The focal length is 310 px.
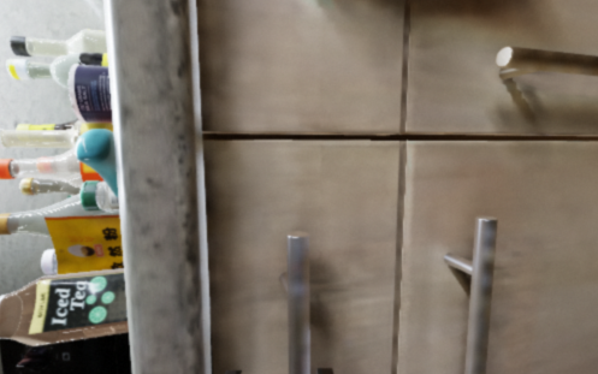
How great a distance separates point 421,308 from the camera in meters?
0.226

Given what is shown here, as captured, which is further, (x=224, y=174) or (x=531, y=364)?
(x=531, y=364)

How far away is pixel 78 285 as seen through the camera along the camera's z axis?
29.7cm

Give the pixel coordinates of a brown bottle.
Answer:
(82, 308)

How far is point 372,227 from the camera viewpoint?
0.681ft

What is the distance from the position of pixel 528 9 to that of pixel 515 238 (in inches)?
6.73

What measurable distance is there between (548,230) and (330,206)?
19.5 cm

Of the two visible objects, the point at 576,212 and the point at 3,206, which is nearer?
the point at 576,212

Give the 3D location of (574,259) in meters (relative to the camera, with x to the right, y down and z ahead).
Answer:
(0.238, 0.063, 0.267)

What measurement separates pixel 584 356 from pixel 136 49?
0.426 m

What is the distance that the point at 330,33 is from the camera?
18.5 cm

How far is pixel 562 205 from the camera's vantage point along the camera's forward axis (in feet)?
0.837

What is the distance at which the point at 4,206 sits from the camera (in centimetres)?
60.7

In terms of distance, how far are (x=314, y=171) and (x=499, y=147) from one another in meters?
0.146

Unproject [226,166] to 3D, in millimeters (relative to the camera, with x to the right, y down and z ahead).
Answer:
(-42, -12, 176)

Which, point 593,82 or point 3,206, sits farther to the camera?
point 3,206

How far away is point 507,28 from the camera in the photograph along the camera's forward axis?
22.1cm

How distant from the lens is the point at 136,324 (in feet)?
0.457
